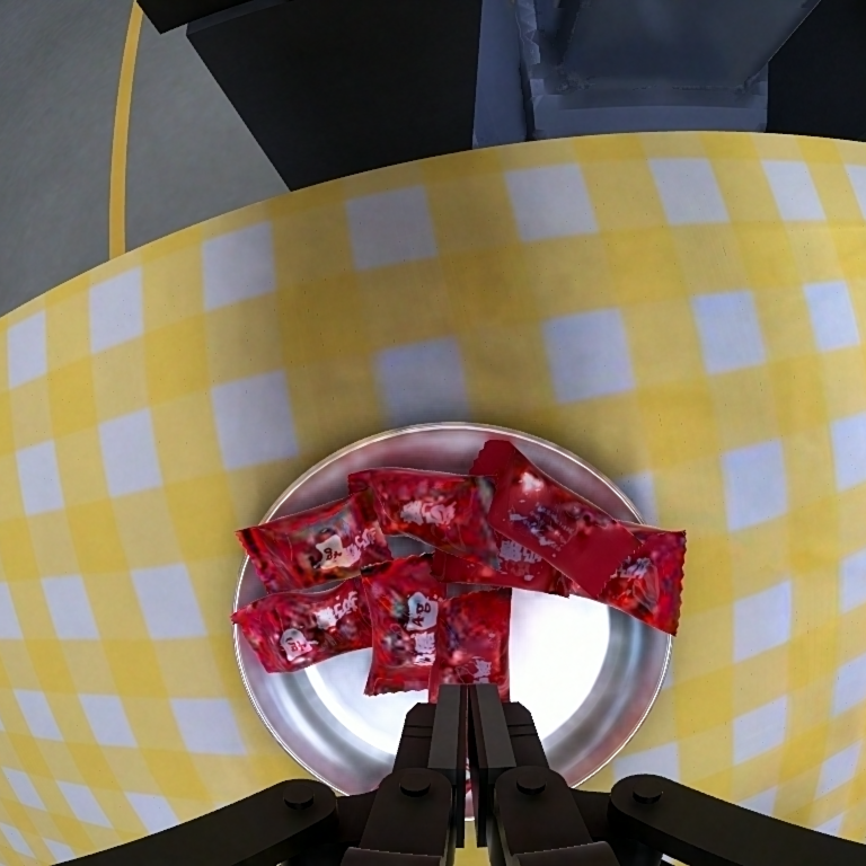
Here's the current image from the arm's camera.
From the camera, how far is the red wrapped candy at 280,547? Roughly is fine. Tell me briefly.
About 0.13 m.
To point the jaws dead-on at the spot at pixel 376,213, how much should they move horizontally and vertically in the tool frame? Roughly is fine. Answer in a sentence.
Aligning the claw with the spot at pixel 376,213 in the end effector's frame takes 0.03 m to the left and 0.14 m up.
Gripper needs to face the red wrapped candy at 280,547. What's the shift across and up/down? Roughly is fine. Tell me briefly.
About 0.05 m to the left and 0.04 m up.
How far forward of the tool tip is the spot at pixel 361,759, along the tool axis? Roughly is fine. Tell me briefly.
Estimated 0.04 m.
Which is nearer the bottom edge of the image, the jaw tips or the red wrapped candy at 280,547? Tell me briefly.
The jaw tips are nearer the bottom of the image than the red wrapped candy at 280,547.
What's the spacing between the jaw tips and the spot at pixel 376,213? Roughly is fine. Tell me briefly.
My estimate: 0.15 m.
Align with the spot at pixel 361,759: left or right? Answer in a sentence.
It's left for the spot at pixel 361,759.
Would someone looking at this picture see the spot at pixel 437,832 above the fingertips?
No.
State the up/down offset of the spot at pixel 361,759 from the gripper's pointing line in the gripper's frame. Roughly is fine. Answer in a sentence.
Moving 0.04 m down aligns it.
